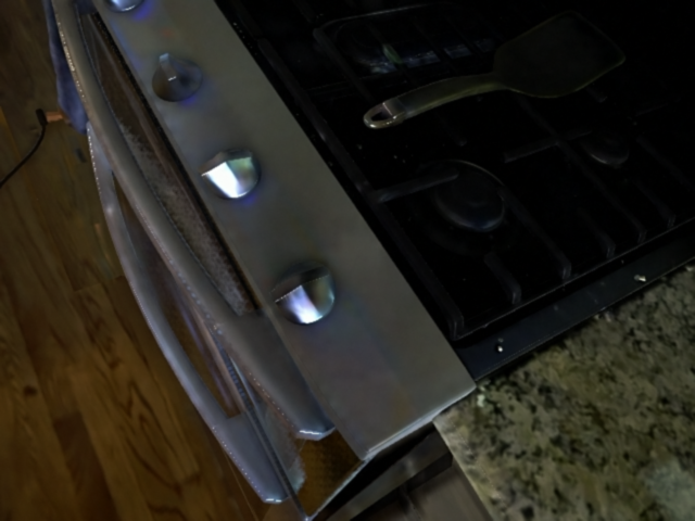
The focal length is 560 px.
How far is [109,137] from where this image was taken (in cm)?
55.0

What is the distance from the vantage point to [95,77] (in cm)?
58.9

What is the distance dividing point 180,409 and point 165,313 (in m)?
0.298

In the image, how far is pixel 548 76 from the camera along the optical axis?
60.3 centimetres

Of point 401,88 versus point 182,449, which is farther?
point 182,449

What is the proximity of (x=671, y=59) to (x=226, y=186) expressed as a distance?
574mm

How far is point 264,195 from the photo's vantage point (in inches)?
17.91

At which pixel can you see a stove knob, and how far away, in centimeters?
[235, 172], 44.7 centimeters

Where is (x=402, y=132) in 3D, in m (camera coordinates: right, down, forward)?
(0.057, -0.131, 0.574)

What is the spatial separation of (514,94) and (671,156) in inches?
9.04

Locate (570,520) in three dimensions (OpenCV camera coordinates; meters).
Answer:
(0.150, 0.174, 0.373)

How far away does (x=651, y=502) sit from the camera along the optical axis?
393 millimetres

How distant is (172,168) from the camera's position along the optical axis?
0.615 meters

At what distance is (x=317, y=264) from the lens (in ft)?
1.378

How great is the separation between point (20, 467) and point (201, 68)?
3.272ft

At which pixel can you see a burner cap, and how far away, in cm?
[472,201], 52.1 cm

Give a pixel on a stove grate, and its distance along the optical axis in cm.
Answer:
(606,244), 48.9 cm

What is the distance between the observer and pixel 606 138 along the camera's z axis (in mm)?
613

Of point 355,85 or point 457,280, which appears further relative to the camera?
point 355,85

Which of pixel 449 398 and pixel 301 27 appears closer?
pixel 449 398
